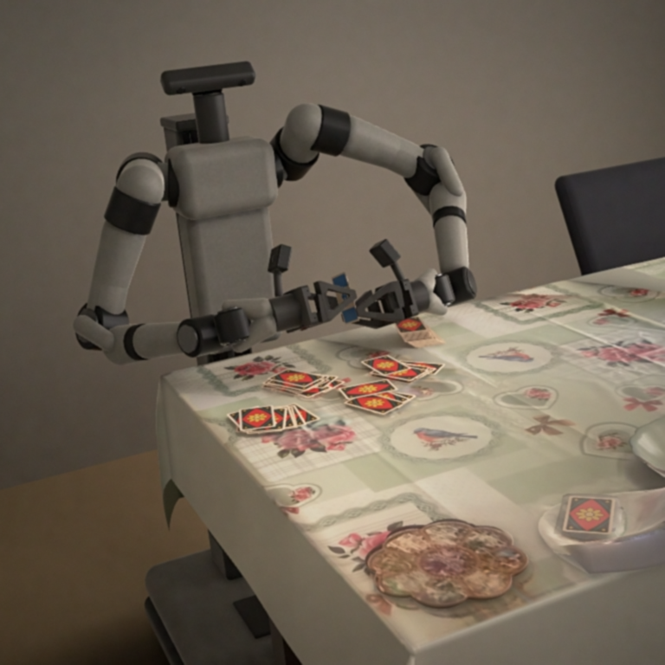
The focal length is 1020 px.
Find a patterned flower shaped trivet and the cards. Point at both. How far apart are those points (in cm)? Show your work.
Patterned flower shaped trivet: pixel (423, 574), depth ≈ 112.4 cm
Cards: pixel (394, 401), depth ≈ 160.2 cm
Gap across the image ≈ 15.8 cm
Depth gap = 160.2 − 112.4 = 47.8 cm
Straight-line distance = √(gap across the image² + depth gap²) = √(15.8² + 47.8²) = 50.3 cm
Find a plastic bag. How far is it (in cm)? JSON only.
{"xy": [590, 526], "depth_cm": 116.8}
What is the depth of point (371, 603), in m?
1.090
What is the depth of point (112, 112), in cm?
318.0
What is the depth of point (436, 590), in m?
1.093
